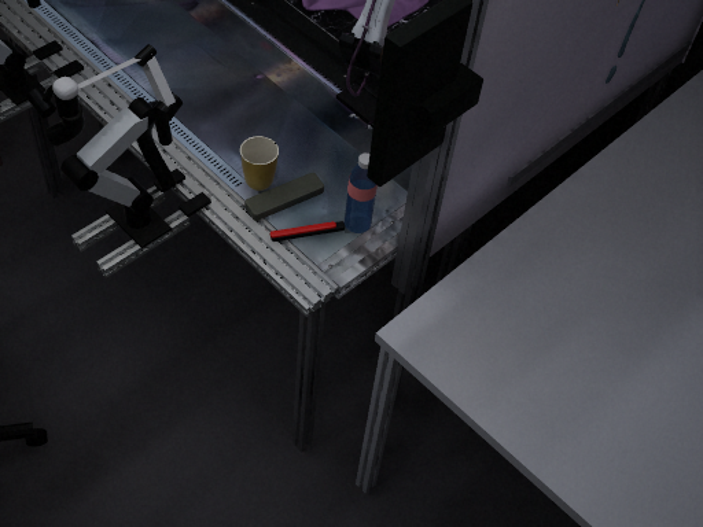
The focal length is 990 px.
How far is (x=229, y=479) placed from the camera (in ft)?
8.561

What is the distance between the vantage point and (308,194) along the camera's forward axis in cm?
218.0

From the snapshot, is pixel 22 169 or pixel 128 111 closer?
pixel 128 111

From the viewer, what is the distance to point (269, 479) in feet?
8.588

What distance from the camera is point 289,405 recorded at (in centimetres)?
275.1

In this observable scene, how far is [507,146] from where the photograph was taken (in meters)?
2.183

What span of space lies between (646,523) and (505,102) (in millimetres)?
863

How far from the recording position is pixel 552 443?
1904 mm

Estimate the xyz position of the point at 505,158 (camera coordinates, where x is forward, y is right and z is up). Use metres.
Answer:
(2.226, 0.348, 0.236)

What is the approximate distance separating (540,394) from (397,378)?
0.335 meters

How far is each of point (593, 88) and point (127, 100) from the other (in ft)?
3.641

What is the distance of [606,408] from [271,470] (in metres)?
1.020

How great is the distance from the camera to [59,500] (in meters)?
2.543

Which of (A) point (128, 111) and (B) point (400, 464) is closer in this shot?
(A) point (128, 111)

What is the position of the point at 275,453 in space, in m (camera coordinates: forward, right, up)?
(2.663, -0.205, -0.512)

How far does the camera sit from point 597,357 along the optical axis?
202.8cm

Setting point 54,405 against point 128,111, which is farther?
point 54,405
